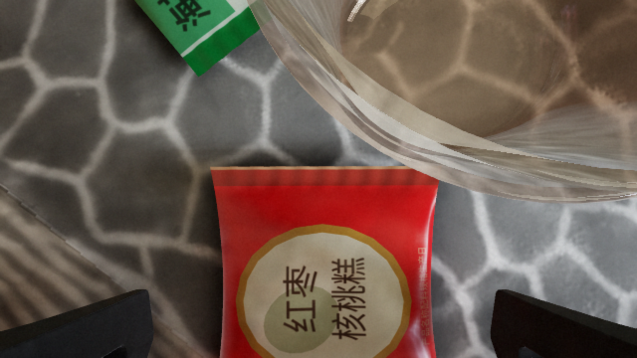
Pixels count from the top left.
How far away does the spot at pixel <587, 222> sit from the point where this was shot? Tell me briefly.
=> Roughly 0.126 m from the viewpoint.
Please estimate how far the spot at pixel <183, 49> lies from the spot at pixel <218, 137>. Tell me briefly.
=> ~0.028 m
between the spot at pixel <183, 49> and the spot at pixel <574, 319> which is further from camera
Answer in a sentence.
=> My answer is the spot at pixel <183, 49>.
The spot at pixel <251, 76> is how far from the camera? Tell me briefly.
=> Roughly 0.133 m.
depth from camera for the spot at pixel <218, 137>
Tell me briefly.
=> Around 0.130 m.
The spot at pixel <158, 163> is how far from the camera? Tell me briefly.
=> Maybe 0.130 m.
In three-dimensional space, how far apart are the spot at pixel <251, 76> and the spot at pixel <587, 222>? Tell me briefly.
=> Close to 0.109 m.
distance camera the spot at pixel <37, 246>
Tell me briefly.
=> Looks like 0.127 m.
